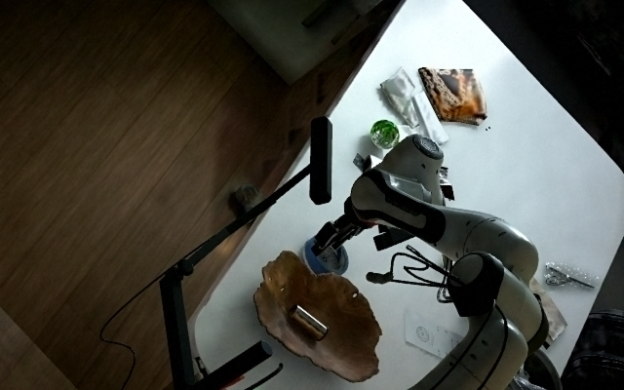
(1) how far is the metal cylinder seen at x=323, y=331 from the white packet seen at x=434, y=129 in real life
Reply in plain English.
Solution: The distance of the white packet seen at x=434, y=129 from the metal cylinder seen at x=323, y=331 is about 2.6 ft.
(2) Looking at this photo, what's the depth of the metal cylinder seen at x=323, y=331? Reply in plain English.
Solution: The camera sees the metal cylinder seen at x=323, y=331 at a depth of 14.6 ft.
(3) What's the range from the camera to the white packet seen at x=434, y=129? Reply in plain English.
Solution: The camera sees the white packet seen at x=434, y=129 at a depth of 16.7 ft.
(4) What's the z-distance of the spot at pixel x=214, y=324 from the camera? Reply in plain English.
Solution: The distance between the lens and the spot at pixel x=214, y=324 is 14.2 ft.
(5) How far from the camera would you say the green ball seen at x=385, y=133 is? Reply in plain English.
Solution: The z-distance from the camera to the green ball seen at x=385, y=133 is 16.0 ft.
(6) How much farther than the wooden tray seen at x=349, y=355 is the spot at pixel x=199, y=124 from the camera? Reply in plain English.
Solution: The spot at pixel x=199, y=124 sits deeper in the scene than the wooden tray seen at x=349, y=355, by 4.1 ft.
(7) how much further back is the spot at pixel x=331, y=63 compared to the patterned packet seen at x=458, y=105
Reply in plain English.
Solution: Compared with the patterned packet seen at x=458, y=105, the spot at pixel x=331, y=63 is farther from the lens by 3.5 ft.
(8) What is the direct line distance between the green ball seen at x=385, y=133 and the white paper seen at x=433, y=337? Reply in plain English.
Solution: Between the green ball seen at x=385, y=133 and the white paper seen at x=433, y=337, the distance is 1.5 ft.
